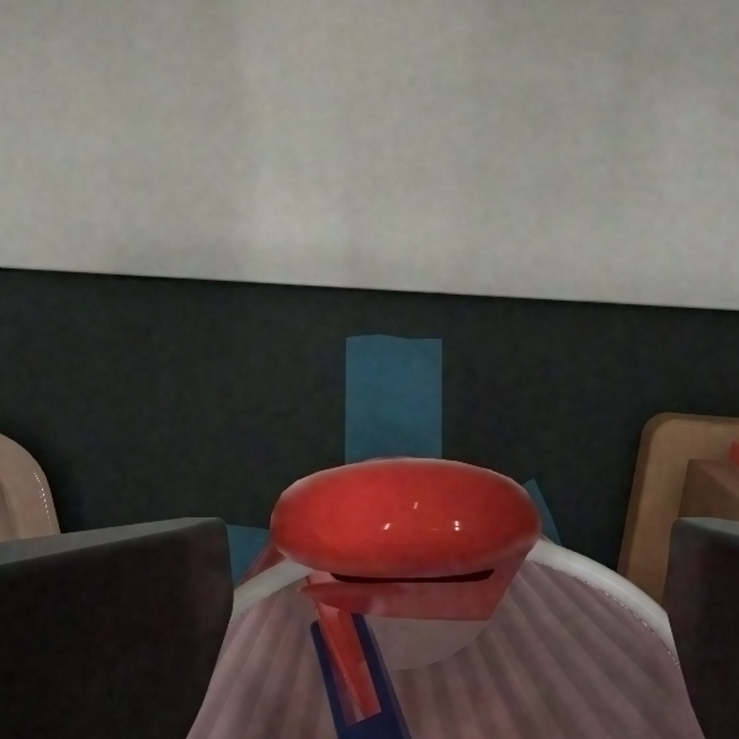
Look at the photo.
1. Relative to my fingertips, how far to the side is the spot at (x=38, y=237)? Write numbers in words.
Ninety-seven millimetres to the left
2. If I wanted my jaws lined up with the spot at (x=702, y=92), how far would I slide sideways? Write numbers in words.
Fifty-seven millimetres to the right
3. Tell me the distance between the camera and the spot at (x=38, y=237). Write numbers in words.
Two hundred twenty-five millimetres
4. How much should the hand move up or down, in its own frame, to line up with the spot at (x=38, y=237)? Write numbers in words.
Thirteen millimetres up
